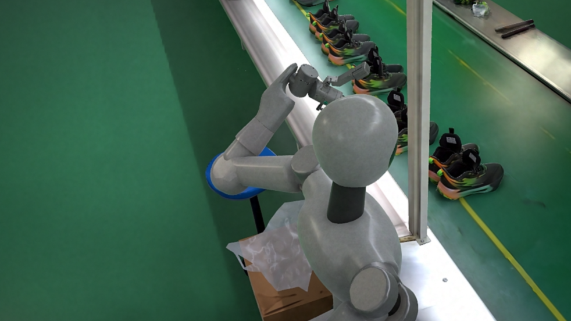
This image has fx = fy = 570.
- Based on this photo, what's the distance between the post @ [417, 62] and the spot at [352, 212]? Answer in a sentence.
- The distance is about 42 centimetres.
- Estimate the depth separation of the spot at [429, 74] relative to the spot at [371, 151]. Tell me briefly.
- Estimated 29 centimetres.
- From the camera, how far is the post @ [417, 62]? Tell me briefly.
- Depth: 139 centimetres.
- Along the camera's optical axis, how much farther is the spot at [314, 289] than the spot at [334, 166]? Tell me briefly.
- 109 centimetres behind.
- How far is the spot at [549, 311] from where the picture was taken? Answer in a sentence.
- It's about 154 centimetres away.
